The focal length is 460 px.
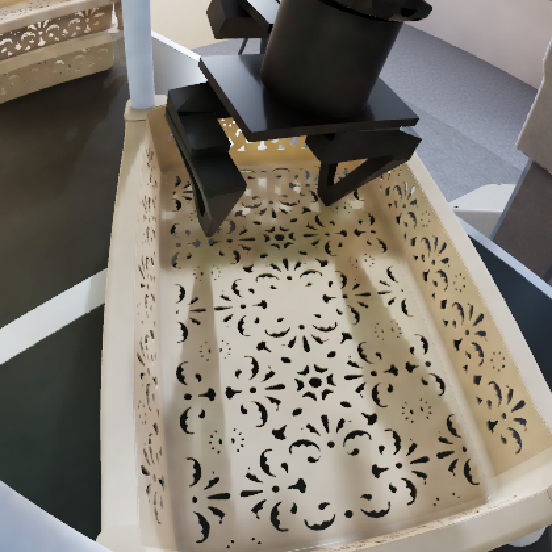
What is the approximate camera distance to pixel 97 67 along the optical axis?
447 mm

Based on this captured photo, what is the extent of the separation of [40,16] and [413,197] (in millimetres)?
371

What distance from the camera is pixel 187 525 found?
180 mm

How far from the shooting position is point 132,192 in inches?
9.78

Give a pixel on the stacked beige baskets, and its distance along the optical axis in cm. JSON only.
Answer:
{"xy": [5, 33], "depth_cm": 35.0}

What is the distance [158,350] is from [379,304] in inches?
5.07

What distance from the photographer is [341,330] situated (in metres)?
0.254

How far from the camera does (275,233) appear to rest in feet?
0.984

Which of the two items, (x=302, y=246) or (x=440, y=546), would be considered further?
(x=302, y=246)

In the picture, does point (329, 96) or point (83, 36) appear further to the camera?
point (83, 36)

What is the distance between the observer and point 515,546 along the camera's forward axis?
0.178 metres

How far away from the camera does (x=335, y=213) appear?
1.041ft

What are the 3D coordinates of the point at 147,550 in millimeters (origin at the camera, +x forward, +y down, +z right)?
(132, 91, -44)

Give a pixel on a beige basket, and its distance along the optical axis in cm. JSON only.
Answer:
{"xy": [538, 494], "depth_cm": 14.6}

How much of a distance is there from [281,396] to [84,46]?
0.395m

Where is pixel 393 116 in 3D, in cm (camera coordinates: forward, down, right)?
(22.5, -8.3, 6.1)

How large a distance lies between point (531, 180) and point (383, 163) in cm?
43.4

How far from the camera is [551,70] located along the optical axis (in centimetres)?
46.0

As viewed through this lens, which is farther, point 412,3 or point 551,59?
point 551,59
